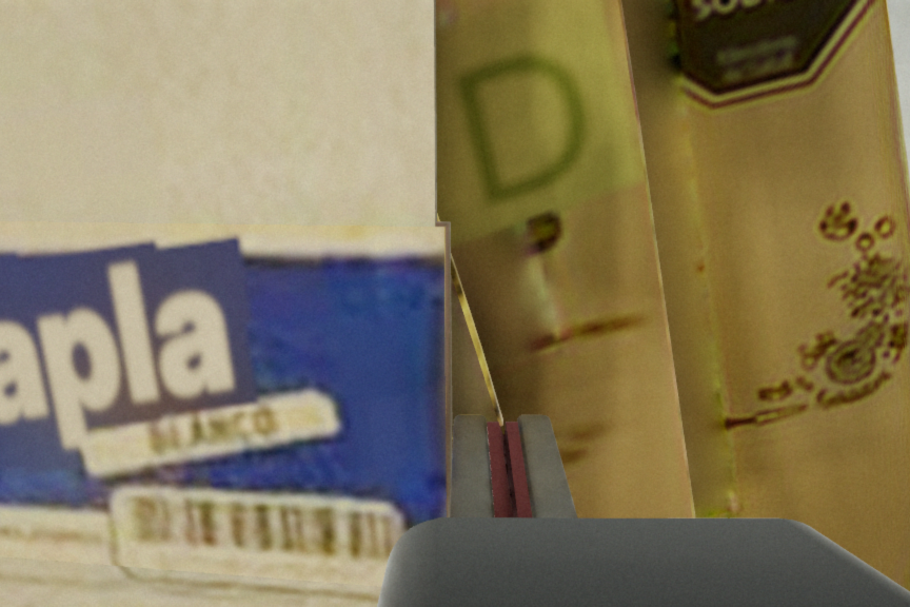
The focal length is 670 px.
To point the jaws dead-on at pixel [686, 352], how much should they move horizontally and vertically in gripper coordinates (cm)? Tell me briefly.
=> It's 8.3 centimetres right and 5.4 centimetres down.
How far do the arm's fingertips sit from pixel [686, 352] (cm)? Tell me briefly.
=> The gap is 16.6 centimetres.
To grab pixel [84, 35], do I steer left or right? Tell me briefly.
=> The answer is left.
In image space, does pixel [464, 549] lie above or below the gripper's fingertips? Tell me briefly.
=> In the shot, pixel [464, 549] is below the gripper's fingertips.
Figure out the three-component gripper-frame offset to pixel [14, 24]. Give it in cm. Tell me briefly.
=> Roughly 9.5 centimetres left, 6.7 centimetres up and 5.0 centimetres forward.
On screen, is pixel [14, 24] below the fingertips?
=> No.
